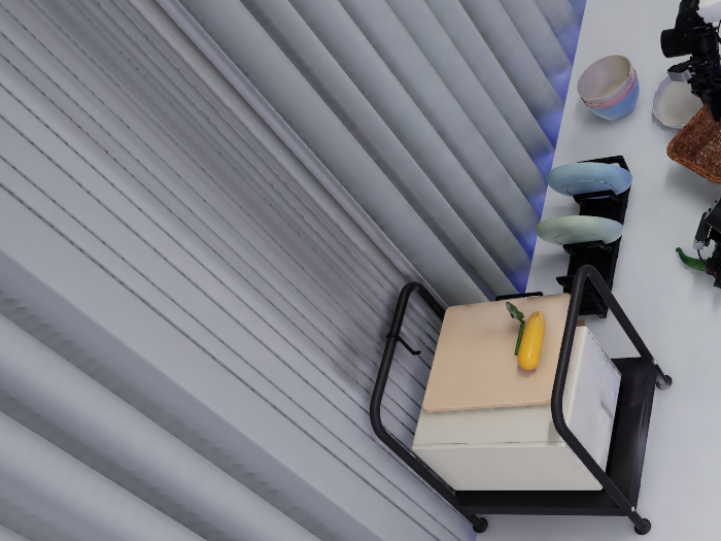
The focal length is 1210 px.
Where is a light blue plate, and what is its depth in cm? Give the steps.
Location: (560, 183)
Edge pixels: (547, 180), (632, 176)
Size in the image = √((632 − 547)² + (180 − 176)²) = 85 px
True size ≈ 19.0 cm
Depth = focal length × true size / size in the image = 1210 × 19.0 / 85 = 270.5 cm
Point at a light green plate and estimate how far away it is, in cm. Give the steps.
Location: (608, 232)
Edge pixels: (535, 232), (624, 228)
Size in the image = √((624 − 535)² + (232 − 228)²) = 89 px
True size ≈ 19.2 cm
Depth = focal length × true size / size in the image = 1210 × 19.2 / 89 = 261.0 cm
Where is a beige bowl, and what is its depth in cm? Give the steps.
Location: (597, 91)
Edge pixels: (585, 100), (627, 58)
Size in the image = √((627 − 585)² + (100 − 58)²) = 59 px
True size ≈ 14.7 cm
Depth = focal length × true size / size in the image = 1210 × 14.7 / 59 = 301.5 cm
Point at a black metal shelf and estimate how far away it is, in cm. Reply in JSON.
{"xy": [627, 431], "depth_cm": 234.8}
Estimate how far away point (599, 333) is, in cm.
263.4
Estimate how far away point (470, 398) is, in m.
2.26
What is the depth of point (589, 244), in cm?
267.7
